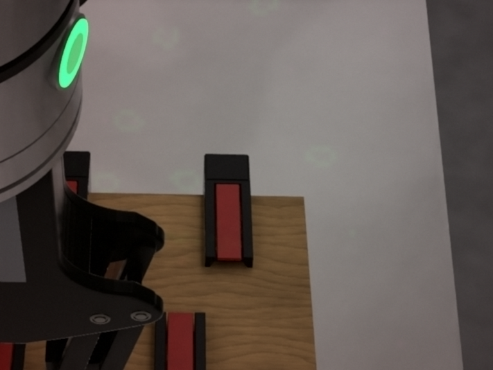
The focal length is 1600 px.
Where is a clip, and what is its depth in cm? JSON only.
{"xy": [223, 180], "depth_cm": 55.7}
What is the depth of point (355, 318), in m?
0.638
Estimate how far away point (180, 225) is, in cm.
54.7
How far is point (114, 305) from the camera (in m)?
0.388
